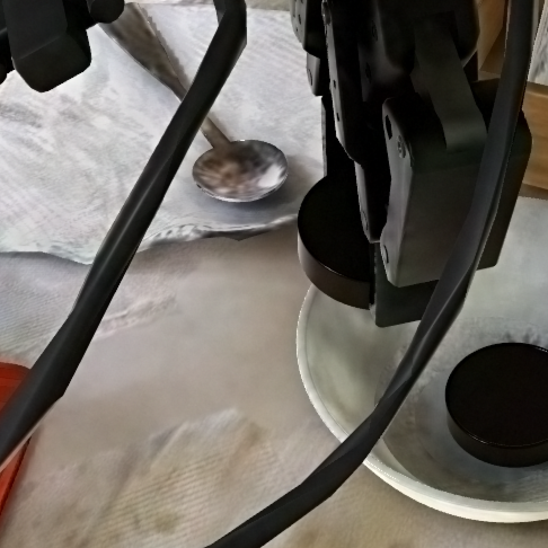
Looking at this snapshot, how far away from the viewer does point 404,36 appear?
0.290m

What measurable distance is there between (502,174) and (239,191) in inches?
14.87

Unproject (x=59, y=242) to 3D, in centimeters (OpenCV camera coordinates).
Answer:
(-9.3, -1.3, 56.7)

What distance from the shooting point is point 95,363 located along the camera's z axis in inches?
20.76

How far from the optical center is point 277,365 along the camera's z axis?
1.713 feet

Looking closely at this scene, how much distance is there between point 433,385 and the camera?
50.6 cm

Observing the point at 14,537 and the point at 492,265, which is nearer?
the point at 492,265

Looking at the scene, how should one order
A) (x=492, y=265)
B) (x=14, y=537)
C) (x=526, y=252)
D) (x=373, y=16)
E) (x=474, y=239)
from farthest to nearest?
(x=526, y=252) → (x=14, y=537) → (x=492, y=265) → (x=373, y=16) → (x=474, y=239)

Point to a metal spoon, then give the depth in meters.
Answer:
(248, 165), 0.594 meters

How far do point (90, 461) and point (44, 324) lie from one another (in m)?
0.075

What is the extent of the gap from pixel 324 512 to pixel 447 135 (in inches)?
8.93

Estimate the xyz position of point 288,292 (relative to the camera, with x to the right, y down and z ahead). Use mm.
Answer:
(6, 8, 549)

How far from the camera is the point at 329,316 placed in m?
0.483

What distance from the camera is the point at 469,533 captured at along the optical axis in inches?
18.33

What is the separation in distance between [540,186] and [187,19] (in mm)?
207

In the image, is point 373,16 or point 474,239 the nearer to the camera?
point 474,239

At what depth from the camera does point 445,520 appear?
470 mm

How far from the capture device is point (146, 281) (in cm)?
55.7
